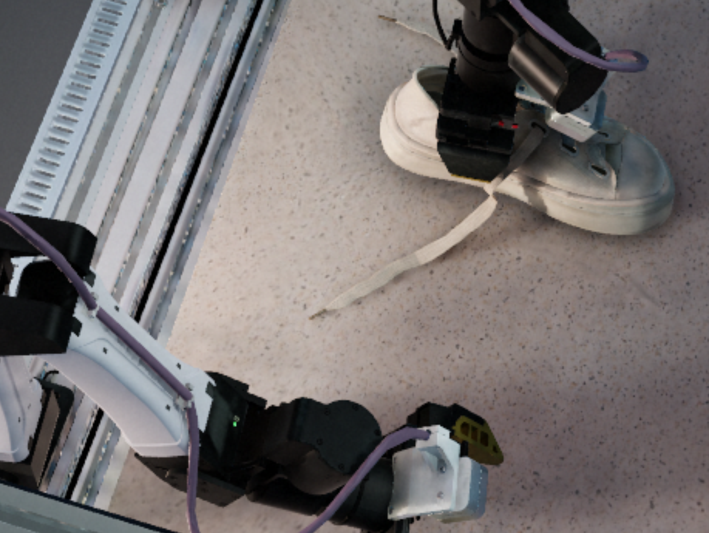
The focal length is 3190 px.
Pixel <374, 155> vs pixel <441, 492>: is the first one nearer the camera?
nope
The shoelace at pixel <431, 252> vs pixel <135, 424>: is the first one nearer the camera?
nope
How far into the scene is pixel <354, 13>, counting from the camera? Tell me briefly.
Somewhere near 2.78 m.
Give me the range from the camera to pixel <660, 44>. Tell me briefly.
Pixel <660, 44> sits about 2.78 m away.
